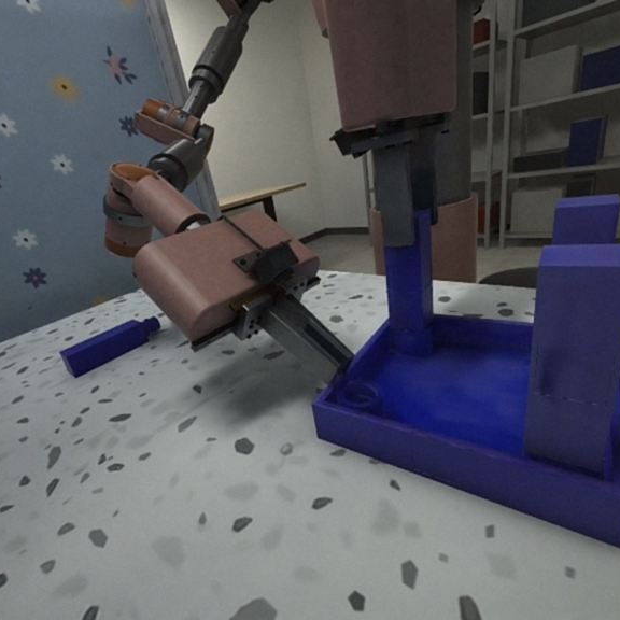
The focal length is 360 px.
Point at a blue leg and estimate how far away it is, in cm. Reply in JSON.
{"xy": [562, 388], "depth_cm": 16.2}
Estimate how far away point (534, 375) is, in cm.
16.7
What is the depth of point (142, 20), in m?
0.748
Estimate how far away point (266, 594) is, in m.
0.177
